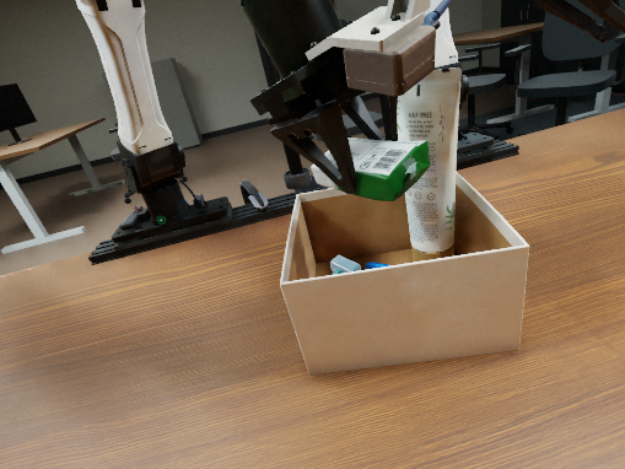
- Is the point at [416, 133] at a shallower depth than the point at [226, 262]?
A) No B) Yes
- B) Yes
- Is the point at [294, 406] at a shallower depth than the point at [92, 289]?
A) Yes B) No
- A) Yes
- Is the point at [522, 448] at a shallower depth than the point at [278, 343]?
A) Yes B) No
- A) Yes
- Depth estimate for the point at [269, 430], please.
A) 41.4 centimeters B) 19.9 centimeters C) 28.7 centimeters
- C) 28.7 centimeters
